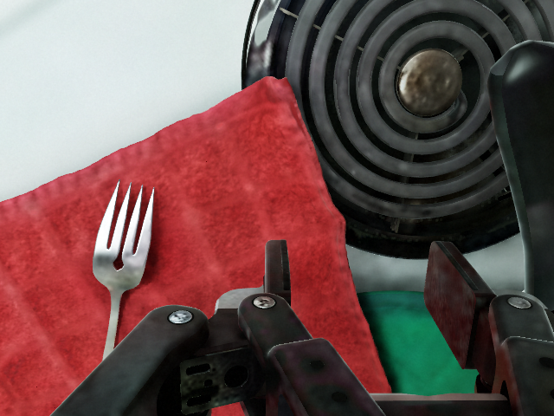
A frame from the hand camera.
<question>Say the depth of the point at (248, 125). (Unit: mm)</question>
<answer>255 millimeters</answer>
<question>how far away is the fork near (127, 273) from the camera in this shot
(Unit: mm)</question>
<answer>266 millimeters</answer>
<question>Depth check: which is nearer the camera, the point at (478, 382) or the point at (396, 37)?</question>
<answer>the point at (478, 382)</answer>
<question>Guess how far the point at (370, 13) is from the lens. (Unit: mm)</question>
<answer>234 millimeters</answer>
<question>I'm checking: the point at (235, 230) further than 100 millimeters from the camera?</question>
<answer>yes</answer>
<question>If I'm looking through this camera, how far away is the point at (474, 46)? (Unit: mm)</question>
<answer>241 millimeters</answer>
